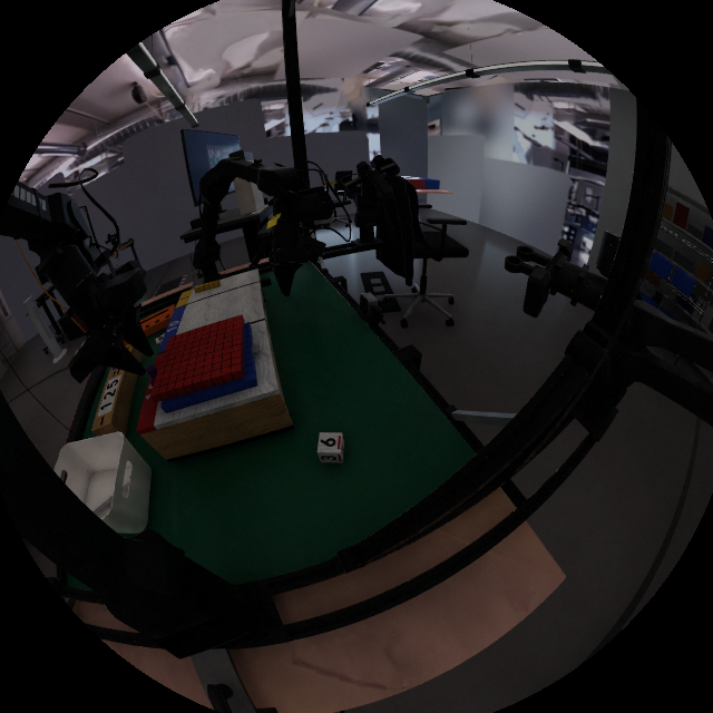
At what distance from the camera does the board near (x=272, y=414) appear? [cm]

33.6 cm

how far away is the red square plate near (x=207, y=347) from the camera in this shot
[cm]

34.1 cm

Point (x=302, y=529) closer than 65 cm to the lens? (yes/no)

yes

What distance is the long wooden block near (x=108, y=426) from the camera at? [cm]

31.4 cm

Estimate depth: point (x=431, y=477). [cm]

30.3 cm

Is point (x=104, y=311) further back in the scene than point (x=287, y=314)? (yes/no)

no

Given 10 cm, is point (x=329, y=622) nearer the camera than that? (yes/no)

no

